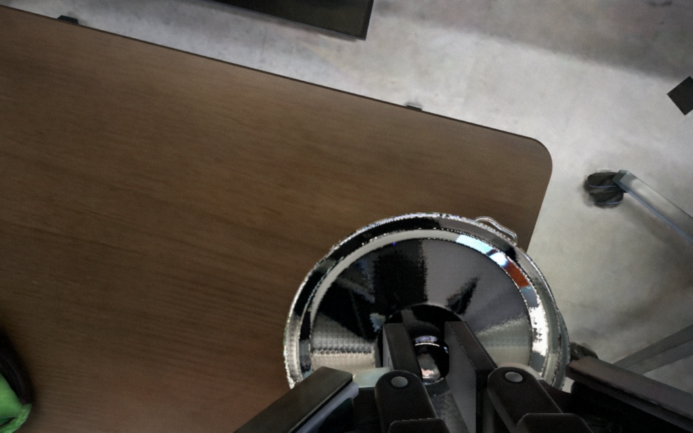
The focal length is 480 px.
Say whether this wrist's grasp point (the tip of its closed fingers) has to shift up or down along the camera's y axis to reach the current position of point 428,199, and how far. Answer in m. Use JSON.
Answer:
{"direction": "up", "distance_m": 0.055}

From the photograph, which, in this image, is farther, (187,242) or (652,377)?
(652,377)

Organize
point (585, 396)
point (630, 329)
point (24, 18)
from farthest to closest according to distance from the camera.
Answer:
1. point (630, 329)
2. point (24, 18)
3. point (585, 396)

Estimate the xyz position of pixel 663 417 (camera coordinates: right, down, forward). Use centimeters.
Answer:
(6.7, 4.2, 10.1)

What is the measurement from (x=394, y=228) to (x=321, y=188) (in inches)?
3.96

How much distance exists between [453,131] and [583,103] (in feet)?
2.661

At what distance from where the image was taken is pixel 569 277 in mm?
994

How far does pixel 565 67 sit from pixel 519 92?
9.8 centimetres

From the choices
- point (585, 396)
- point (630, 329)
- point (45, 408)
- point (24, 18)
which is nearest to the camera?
point (585, 396)

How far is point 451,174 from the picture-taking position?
0.254 metres

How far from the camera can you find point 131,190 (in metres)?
0.252

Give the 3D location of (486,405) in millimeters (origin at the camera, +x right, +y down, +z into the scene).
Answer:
(37, 50, 126)

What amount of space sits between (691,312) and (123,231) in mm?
1153

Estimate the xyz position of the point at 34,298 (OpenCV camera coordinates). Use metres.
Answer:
(-0.170, 0.045, 0.261)

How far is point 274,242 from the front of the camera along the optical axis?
0.849ft

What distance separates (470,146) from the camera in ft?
0.826

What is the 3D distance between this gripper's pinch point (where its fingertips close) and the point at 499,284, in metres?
0.034

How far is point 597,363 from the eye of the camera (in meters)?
0.117

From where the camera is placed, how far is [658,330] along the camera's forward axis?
1018 millimetres

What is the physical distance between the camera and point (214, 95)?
24.4 cm

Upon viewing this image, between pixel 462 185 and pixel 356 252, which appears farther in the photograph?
pixel 462 185

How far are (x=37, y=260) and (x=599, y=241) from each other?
39.25 inches

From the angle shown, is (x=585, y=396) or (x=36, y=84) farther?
(x=36, y=84)

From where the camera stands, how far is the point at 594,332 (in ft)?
3.336

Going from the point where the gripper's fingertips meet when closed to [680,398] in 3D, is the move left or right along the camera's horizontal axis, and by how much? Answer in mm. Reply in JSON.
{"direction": "right", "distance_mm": 44}

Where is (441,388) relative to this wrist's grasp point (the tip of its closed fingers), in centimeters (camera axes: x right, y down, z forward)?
(0.7, 1.6, 0.4)
